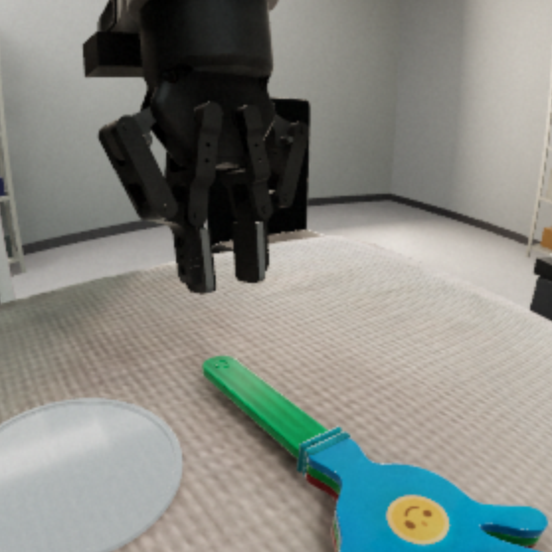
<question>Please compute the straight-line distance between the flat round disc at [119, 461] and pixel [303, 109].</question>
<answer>Roughly 1516 mm.</answer>
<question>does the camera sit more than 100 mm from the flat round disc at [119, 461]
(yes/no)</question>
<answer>yes</answer>
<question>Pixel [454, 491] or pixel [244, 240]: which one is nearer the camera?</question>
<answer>Pixel [454, 491] is the nearer one.</answer>
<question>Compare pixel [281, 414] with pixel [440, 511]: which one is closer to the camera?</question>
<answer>Pixel [440, 511] is closer to the camera.</answer>
